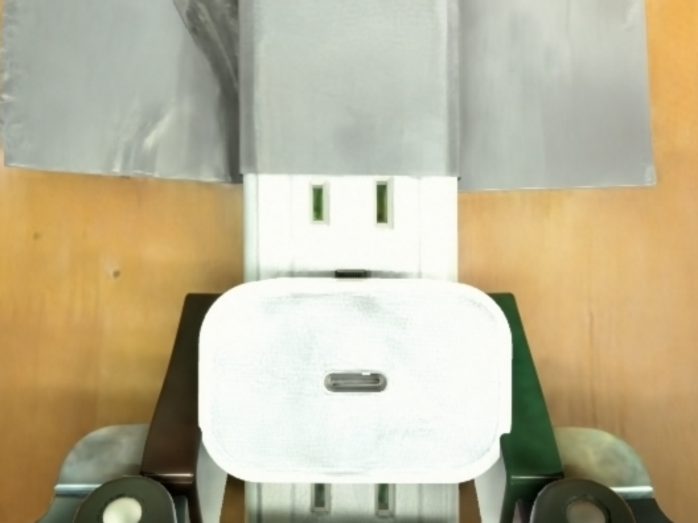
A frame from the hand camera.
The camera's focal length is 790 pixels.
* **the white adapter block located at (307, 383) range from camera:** 0.105 m
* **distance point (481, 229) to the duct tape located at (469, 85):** 0.033 m
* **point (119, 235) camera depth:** 0.182 m
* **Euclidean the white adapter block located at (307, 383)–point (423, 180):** 0.064 m
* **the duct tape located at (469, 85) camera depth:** 0.183 m
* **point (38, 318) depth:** 0.181 m
